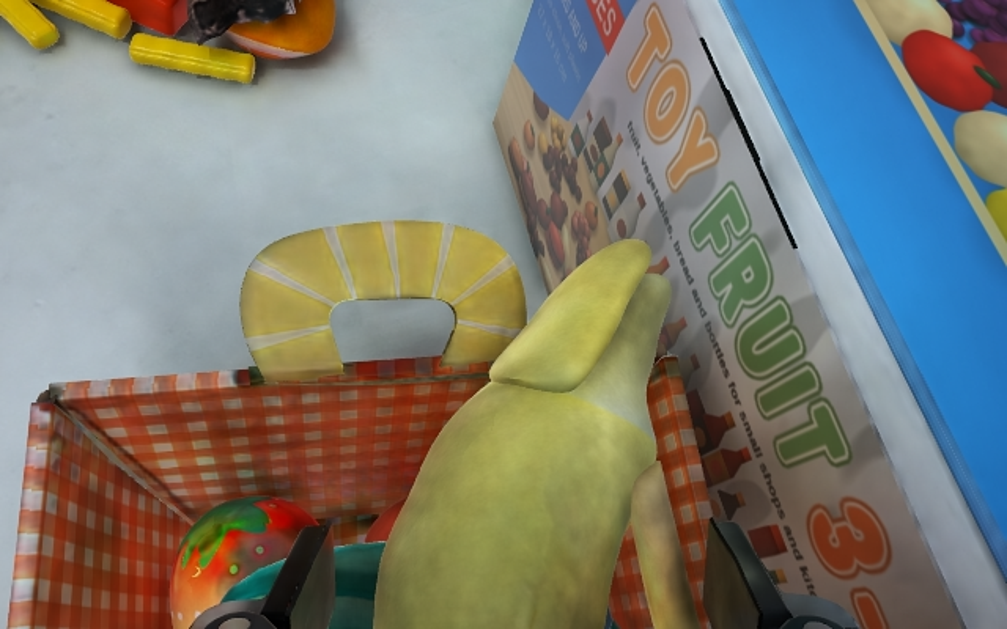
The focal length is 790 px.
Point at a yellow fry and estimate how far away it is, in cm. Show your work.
Location: (225, 66)
Endpoints: (129, 46), (254, 70)
Size in pixels = √((254 − 129)² + (70 − 46)²) = 127 px
Real size ≈ 5.4 cm
Depth = focal length × real size ÷ size in pixels = 790 × 5.4 ÷ 127 = 33.6 cm
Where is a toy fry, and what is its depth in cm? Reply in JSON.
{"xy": [43, 35], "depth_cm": 34.5}
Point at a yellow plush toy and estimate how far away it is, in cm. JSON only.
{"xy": [520, 459], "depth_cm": 17.6}
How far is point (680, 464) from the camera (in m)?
0.234
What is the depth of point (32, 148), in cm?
33.3
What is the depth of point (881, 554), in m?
0.182
